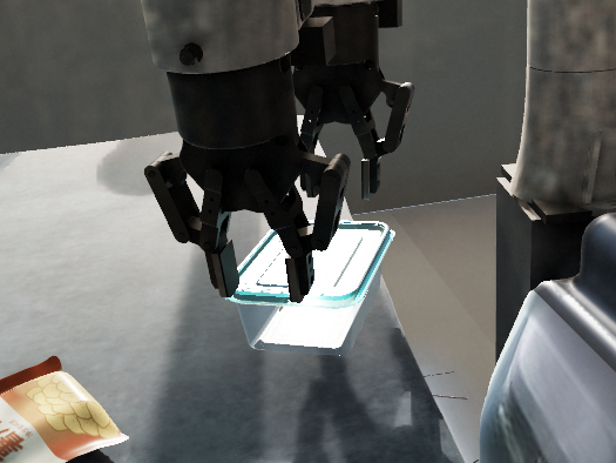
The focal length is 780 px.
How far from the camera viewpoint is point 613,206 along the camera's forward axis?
794 millimetres

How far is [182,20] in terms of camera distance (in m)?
0.42

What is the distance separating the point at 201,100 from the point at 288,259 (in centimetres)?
12.5

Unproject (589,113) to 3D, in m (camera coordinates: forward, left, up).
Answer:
(0.789, -0.282, 0.118)

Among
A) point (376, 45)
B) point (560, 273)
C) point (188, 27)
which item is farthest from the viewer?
point (560, 273)

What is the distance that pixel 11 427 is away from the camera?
0.50 m

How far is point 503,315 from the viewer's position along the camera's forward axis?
3.195ft

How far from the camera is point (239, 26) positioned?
0.42 m

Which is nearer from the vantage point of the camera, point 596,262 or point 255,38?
point 255,38

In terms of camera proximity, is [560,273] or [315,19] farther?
[560,273]

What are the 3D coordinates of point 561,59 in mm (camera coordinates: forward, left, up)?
(782, -252, 171)

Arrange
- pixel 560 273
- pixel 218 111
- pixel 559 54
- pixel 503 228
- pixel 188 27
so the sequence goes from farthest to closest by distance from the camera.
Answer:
pixel 503 228 > pixel 560 273 > pixel 559 54 > pixel 218 111 > pixel 188 27

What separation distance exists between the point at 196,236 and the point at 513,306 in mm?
513

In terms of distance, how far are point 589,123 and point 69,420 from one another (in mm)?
571

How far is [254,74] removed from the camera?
0.44 meters

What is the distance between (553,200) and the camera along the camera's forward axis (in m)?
0.82

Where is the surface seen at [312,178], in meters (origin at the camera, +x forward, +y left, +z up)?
(0.485, -0.003, 0.033)

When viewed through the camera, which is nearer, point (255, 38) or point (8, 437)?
point (255, 38)

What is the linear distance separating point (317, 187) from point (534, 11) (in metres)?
0.43

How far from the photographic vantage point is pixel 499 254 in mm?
968

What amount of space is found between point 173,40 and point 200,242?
15.1 cm

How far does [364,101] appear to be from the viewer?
2.232 ft

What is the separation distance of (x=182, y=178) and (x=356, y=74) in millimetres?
226
